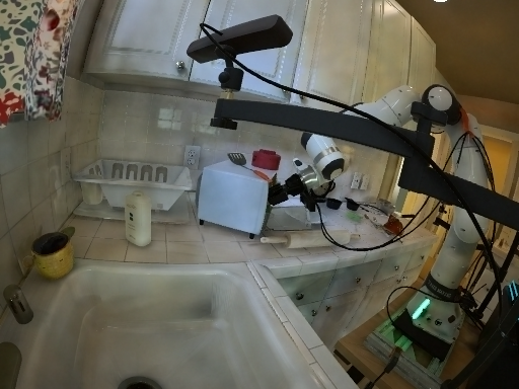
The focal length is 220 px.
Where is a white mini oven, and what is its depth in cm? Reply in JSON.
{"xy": [220, 182], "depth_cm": 69.7}
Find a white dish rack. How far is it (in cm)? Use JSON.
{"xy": [89, 184], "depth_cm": 59.5}
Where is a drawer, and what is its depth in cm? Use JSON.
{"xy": [395, 265], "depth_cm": 96.0}
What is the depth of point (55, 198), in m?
0.452
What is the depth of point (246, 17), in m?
0.620
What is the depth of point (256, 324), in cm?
40.6
